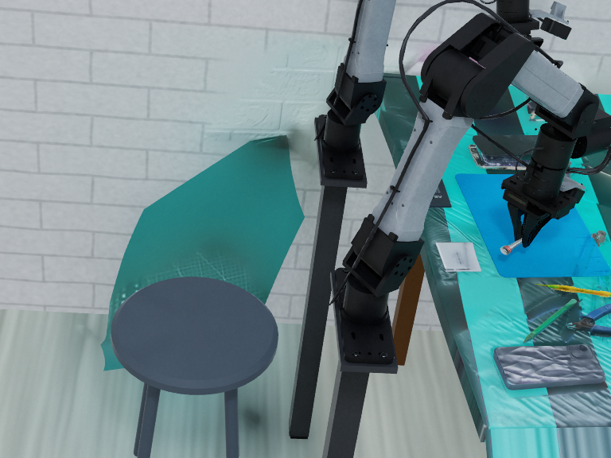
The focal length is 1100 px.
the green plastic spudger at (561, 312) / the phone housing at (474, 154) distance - 0.44 metres
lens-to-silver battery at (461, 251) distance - 1.77 metres
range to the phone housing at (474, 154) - 2.02 metres
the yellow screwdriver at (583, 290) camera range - 1.72 metres
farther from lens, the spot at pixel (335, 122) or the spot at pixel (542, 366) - the spot at pixel (335, 122)
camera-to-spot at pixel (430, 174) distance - 1.48 metres
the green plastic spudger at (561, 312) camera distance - 1.67 metres
